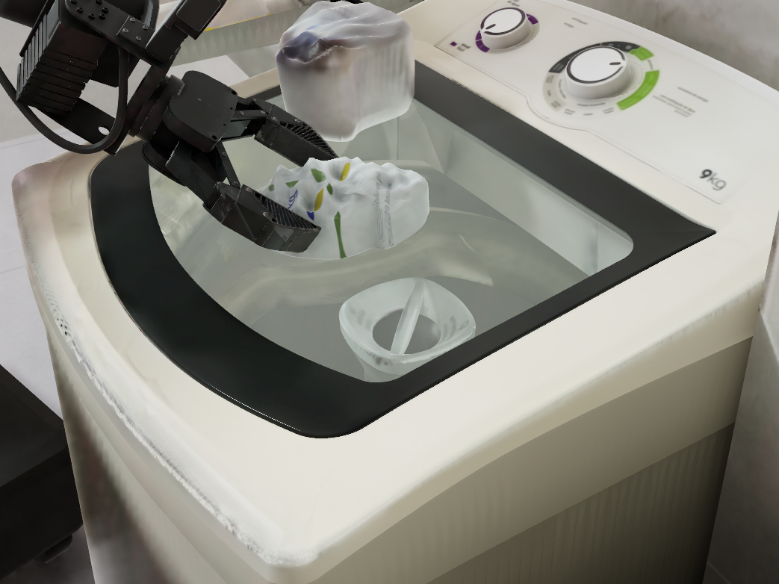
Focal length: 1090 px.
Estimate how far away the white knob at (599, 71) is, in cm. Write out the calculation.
Actual size: about 5.8 cm
Opposite edges: (566, 80), (628, 65)
Apparent size = sqrt((628 - 566)^2 + (80 - 65)^2) = 64 px
Depth = focal length * actual size / apparent size = 1090 * 5.8 / 64 = 98.8 cm
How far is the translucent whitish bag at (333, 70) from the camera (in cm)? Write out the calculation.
Actual size: about 13.0 cm
Opposite edges: (277, 70), (414, 70)
Apparent size = 414 - 277 = 137 px
Depth = focal length * actual size / apparent size = 1090 * 13.0 / 137 = 103.4 cm
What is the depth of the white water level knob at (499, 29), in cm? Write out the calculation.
Actual size: about 5.1 cm
Opposite edges: (481, 35), (528, 20)
Apparent size = sqrt((528 - 481)^2 + (35 - 20)^2) = 49 px
Depth = focal length * actual size / apparent size = 1090 * 5.1 / 49 = 113.4 cm
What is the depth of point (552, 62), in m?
1.088
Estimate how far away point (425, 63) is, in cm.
115.3
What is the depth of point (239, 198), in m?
0.810
